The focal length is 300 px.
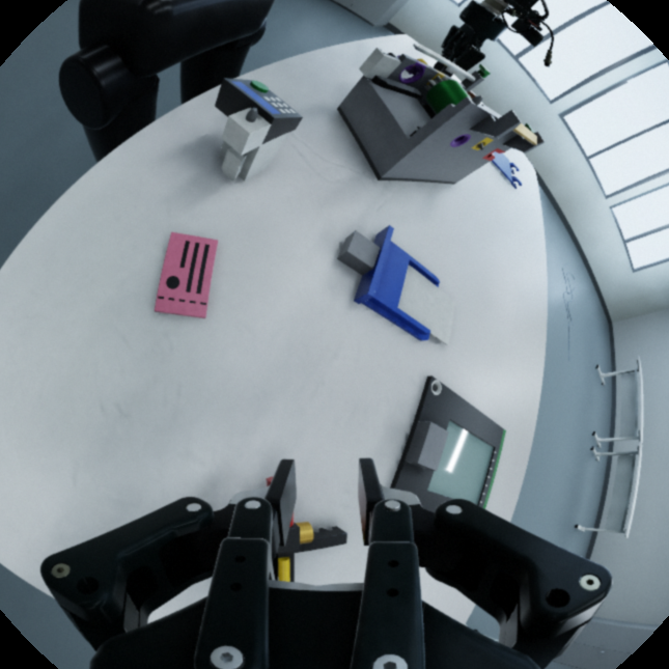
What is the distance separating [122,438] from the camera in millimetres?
138

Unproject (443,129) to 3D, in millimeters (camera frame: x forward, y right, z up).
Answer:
(207, 95, 181)

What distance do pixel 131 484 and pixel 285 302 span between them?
0.16m

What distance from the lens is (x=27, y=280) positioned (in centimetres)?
11.7

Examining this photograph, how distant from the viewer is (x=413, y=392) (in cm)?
25.0

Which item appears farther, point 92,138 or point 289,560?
point 92,138

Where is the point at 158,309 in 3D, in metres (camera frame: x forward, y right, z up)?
(0.160, -0.108, 0.015)

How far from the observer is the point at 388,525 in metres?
0.07

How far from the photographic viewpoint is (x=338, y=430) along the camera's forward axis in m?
0.21

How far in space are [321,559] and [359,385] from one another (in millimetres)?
141

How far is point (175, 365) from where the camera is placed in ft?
0.54

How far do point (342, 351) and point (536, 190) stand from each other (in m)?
0.83

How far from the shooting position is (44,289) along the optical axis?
0.12 metres

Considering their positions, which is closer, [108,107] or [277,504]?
[277,504]

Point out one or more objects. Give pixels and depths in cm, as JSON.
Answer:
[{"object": "keypad panel", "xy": [243, 104], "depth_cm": 15.0}, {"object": "ticket", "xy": [186, 284], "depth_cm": 17.2}]

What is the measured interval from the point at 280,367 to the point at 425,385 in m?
0.13

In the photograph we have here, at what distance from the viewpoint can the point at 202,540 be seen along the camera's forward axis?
0.07 metres

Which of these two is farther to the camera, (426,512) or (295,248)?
(295,248)
